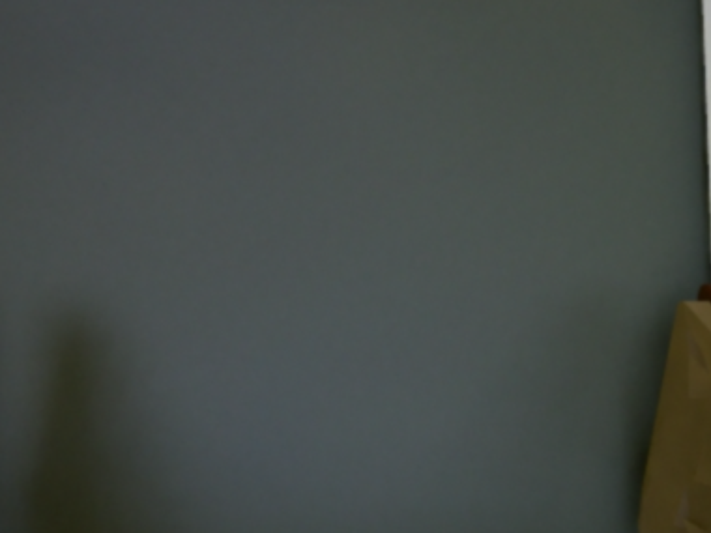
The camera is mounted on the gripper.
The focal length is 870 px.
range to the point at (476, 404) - 8 cm
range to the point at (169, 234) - 9 cm
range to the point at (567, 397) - 8 cm
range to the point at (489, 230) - 9 cm
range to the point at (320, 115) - 9 cm
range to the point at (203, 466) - 9 cm
